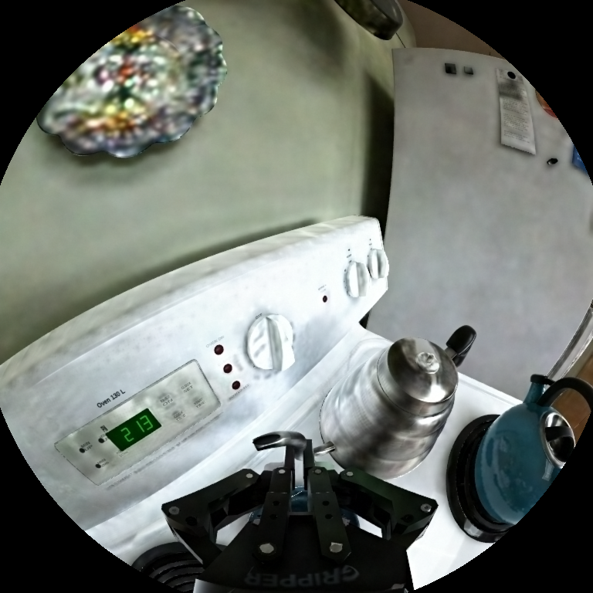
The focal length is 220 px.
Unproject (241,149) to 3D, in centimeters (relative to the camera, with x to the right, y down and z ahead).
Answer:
(-7.8, -20.8, 25.3)

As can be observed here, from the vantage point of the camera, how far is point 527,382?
36.4 centimetres

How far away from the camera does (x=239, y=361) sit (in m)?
0.169

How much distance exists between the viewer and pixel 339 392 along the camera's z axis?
0.199m

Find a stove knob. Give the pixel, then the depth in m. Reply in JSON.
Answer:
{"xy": [264, 348], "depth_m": 0.176}

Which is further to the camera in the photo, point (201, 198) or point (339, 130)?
point (339, 130)

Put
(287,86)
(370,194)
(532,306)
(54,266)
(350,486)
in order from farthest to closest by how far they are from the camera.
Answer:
(370,194)
(532,306)
(287,86)
(54,266)
(350,486)

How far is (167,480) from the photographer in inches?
4.48

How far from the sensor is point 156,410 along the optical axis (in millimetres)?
116

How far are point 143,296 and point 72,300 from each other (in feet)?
0.468

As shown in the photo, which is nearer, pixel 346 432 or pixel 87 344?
pixel 87 344

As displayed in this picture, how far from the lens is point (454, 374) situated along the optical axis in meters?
0.135

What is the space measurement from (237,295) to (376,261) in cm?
24.5

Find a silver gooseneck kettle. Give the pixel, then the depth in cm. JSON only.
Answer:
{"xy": [371, 408], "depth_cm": 14.5}

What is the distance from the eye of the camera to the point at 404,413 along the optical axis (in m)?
0.127

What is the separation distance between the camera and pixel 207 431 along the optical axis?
146 millimetres

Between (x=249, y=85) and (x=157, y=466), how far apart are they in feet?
1.484

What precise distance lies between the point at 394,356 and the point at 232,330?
12.7cm

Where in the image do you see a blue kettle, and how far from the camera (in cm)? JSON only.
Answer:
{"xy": [504, 427], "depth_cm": 15.6}

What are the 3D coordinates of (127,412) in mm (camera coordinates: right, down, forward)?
(-113, 78, 100)
